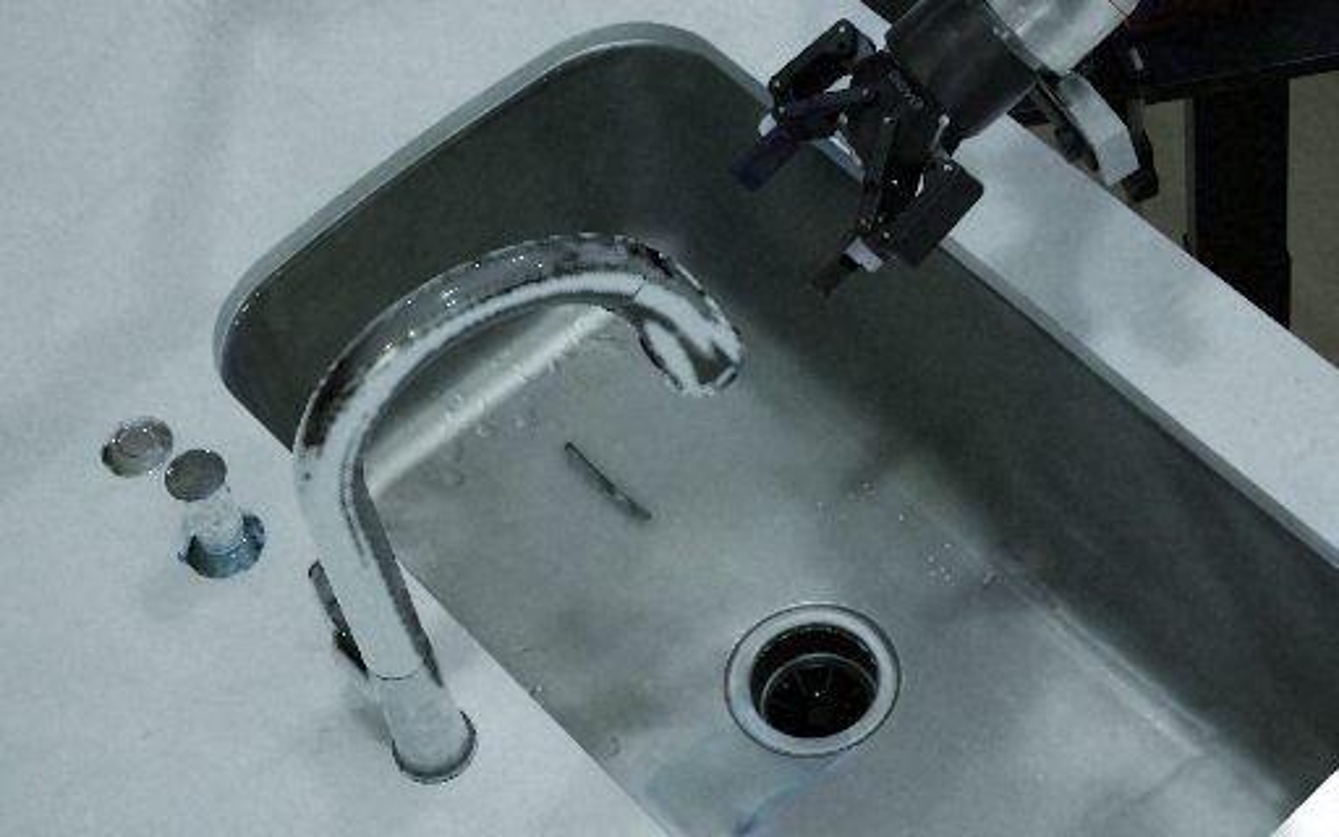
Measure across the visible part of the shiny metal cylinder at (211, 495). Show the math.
True size ≈ 3.1 cm
Edges: (183, 510), (229, 487)
Size in the image = sqrt((229 - 183)^2 + (510 - 487)^2) = 51 px
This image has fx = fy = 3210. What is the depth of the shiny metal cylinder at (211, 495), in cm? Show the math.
Depth = focal length * true size / size in the image = 3210 * 3.1 / 51 = 195.1 cm
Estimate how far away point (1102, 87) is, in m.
2.284
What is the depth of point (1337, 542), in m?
1.891
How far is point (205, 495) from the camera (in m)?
1.920
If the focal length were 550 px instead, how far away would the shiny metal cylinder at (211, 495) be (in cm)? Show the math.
Depth = focal length * true size / size in the image = 550 * 3.1 / 51 = 33.4 cm
